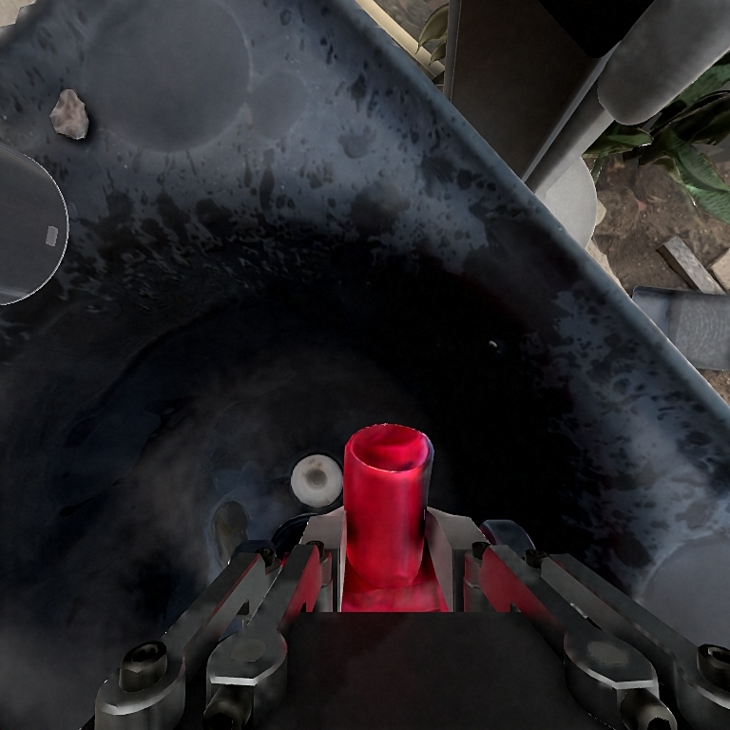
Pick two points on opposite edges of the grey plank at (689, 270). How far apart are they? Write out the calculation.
Real size ≈ 23.2 cm
Edges: (666, 242), (708, 293)
Apparent size = sqrt((708 - 666)^2 + (293 - 242)^2) = 66 px
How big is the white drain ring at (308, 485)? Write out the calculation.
Real size ≈ 5.9 cm
Edges: (298, 499), (335, 462)
Apparent size = sqrt((335 - 298)^2 + (499 - 462)^2) = 52 px
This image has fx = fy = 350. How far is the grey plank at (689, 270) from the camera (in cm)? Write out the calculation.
Distance = focal length * real size / apparent size = 350 * 23.2 / 66 = 123.0 cm
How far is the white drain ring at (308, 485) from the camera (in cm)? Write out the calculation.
Distance = focal length * real size / apparent size = 350 * 5.9 / 52 = 39.7 cm
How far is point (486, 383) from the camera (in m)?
0.281
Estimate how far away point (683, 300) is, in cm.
126.3
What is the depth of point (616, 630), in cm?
6.1
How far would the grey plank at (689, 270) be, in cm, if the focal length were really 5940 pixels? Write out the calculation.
Distance = focal length * real size / apparent size = 5940 * 23.2 / 66 = 2088.0 cm
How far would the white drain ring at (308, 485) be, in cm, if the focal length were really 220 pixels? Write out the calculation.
Distance = focal length * real size / apparent size = 220 * 5.9 / 52 = 25.0 cm
